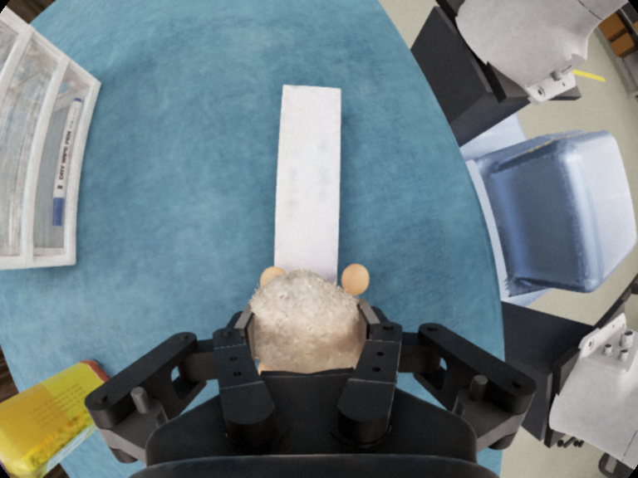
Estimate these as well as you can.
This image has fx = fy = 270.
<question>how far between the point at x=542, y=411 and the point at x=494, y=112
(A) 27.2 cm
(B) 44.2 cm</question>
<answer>(B)</answer>
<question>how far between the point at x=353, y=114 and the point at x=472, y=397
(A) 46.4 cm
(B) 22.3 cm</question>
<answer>(B)</answer>
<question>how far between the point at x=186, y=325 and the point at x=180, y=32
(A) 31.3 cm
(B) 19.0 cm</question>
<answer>(A)</answer>
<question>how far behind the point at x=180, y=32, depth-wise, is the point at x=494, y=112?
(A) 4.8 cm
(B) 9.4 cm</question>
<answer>(B)</answer>
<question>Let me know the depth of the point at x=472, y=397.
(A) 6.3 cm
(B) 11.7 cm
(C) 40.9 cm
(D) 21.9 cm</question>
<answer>(A)</answer>
